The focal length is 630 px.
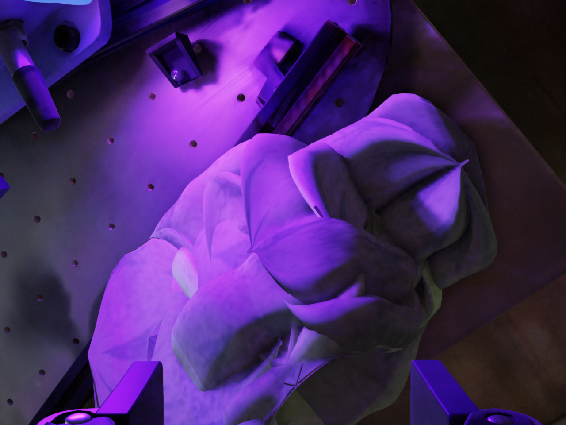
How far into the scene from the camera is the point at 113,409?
12.4 centimetres

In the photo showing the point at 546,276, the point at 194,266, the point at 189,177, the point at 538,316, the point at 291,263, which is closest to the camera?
the point at 291,263

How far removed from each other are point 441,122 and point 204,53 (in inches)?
5.76

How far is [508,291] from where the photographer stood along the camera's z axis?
362mm

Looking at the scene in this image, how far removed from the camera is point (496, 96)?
3.394 ft

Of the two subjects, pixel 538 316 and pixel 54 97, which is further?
pixel 538 316

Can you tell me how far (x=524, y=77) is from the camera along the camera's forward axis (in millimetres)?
1016

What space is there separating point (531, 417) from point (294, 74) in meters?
0.24

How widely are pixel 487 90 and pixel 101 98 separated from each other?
0.79m

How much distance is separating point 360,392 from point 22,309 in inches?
9.98

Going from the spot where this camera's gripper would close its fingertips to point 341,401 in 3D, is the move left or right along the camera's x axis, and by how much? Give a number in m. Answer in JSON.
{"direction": "right", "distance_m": 0.030}

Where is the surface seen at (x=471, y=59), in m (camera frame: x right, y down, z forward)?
(0.308, -0.249, 1.035)

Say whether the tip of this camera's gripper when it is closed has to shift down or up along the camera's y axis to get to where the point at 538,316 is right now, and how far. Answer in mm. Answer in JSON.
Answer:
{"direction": "down", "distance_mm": 131}

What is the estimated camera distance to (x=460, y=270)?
31.5 cm

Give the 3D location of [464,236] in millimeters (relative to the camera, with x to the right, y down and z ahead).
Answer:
(91, 12, 316)

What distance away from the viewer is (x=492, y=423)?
0.11 meters

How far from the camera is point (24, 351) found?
0.46 metres

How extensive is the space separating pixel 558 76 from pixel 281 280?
0.88 metres

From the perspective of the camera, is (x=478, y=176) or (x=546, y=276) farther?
(x=546, y=276)

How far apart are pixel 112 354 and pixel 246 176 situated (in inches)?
4.42

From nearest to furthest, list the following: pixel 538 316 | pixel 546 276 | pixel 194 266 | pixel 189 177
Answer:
pixel 194 266, pixel 546 276, pixel 189 177, pixel 538 316

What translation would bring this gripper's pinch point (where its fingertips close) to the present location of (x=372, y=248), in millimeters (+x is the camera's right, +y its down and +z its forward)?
(39, -31, 121)

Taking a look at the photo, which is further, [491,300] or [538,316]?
[538,316]

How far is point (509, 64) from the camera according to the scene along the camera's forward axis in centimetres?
101.9

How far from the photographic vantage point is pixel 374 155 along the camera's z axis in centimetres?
31.1

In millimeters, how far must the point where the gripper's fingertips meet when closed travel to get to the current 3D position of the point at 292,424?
184

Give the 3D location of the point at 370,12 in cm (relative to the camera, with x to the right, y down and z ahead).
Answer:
(4.7, -10.8, 34.3)
